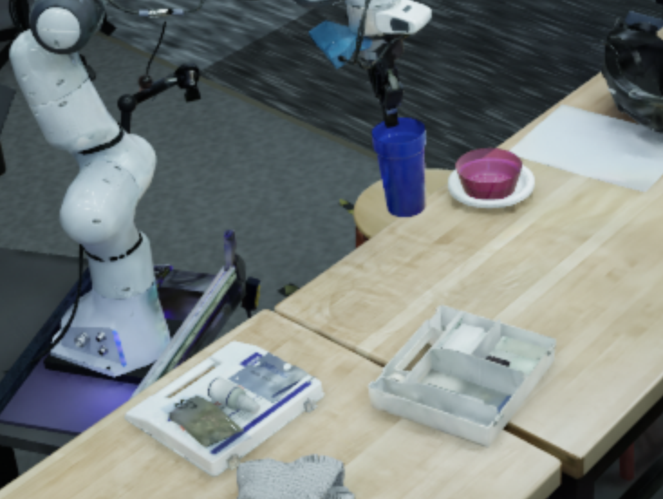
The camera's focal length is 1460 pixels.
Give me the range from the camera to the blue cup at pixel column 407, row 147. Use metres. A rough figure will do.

2.4 meters

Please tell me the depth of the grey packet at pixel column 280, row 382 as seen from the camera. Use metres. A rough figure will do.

2.2 meters

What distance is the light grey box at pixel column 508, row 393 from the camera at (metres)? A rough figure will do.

2.2 meters

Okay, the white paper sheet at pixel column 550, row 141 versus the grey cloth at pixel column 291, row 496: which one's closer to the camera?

the grey cloth

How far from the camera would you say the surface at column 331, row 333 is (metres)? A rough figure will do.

2.3 meters

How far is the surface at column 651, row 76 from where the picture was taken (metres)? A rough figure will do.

2.8 meters

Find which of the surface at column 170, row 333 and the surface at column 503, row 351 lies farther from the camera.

the surface at column 170, row 333

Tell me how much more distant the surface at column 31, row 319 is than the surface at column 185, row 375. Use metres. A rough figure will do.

0.6 meters

